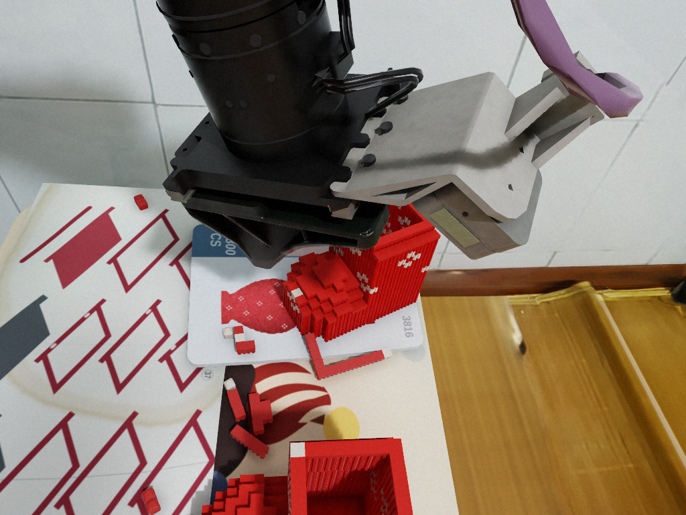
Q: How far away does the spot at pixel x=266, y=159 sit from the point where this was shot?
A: It's 20.1 cm away.
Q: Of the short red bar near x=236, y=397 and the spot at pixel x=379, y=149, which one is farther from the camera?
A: My answer is the short red bar near x=236, y=397.
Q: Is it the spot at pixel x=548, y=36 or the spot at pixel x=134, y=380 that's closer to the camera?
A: Should be the spot at pixel x=548, y=36.
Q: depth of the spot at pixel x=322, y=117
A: That's 19.5 cm.
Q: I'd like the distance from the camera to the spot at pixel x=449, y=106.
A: I'd estimate 18.8 cm.
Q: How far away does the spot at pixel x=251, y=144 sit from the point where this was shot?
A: Somewhere near 19.6 cm.
